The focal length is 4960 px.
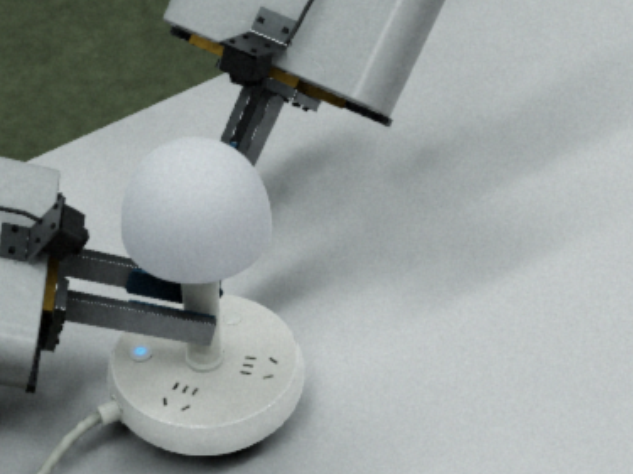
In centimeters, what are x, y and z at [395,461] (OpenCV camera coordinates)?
(4.8, 13.5, 298.6)

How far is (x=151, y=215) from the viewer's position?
9.388 ft

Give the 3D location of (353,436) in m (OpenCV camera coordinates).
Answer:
(0.022, 0.120, 3.002)

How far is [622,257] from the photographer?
3.101 m

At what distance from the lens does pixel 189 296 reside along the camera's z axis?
2934mm

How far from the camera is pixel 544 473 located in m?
2.974

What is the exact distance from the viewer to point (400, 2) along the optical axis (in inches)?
117.93

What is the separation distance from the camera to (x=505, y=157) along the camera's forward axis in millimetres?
3169

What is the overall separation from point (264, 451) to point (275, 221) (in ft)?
0.648

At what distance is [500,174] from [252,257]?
0.320 metres

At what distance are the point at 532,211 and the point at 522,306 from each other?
0.084m

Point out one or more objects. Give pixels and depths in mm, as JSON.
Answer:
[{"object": "white table lamp", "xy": [216, 218], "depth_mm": 2856}]

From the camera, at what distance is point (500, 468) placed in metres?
2.978

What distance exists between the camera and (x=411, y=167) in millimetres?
3166

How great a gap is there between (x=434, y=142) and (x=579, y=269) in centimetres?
14.8
